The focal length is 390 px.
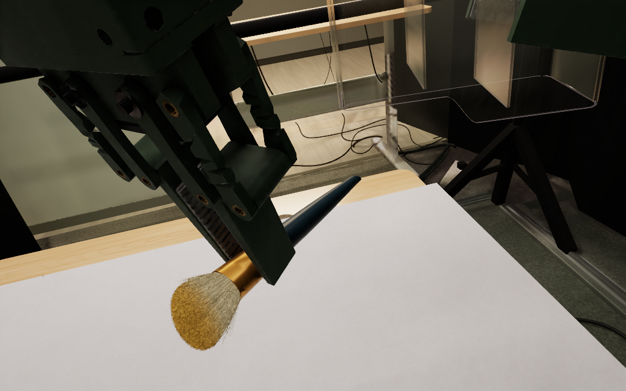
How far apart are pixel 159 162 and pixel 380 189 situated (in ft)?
1.71

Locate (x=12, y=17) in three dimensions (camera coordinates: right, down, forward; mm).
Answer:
(-86, -51, 112)

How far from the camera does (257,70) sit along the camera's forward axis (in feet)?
0.43

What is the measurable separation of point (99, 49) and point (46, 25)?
1.9cm

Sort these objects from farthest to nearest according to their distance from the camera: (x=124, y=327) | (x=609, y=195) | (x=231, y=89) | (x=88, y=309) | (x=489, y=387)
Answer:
(x=609, y=195) > (x=88, y=309) > (x=124, y=327) > (x=489, y=387) > (x=231, y=89)

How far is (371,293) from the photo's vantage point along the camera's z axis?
1.456 feet

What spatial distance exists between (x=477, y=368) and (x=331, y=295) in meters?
0.17

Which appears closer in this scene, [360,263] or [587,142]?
[360,263]

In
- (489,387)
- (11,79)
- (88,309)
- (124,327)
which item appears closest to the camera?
(489,387)

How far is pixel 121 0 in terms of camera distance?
0.285 feet

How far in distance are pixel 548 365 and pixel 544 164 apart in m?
1.62

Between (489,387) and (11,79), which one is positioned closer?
(489,387)

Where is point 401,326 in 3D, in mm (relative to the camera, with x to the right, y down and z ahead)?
(91, 134, 400)

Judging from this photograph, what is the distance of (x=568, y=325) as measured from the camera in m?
0.38

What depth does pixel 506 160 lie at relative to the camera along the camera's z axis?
1472mm

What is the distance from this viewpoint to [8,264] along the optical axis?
2.036 feet

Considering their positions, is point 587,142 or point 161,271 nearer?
point 161,271

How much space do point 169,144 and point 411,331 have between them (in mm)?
338

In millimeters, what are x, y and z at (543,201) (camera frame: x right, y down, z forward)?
(793, 22, 1342)

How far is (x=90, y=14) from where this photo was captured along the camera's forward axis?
0.09 m

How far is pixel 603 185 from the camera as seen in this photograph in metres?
1.36

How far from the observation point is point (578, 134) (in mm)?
1537

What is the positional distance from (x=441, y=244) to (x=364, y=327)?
16.3cm
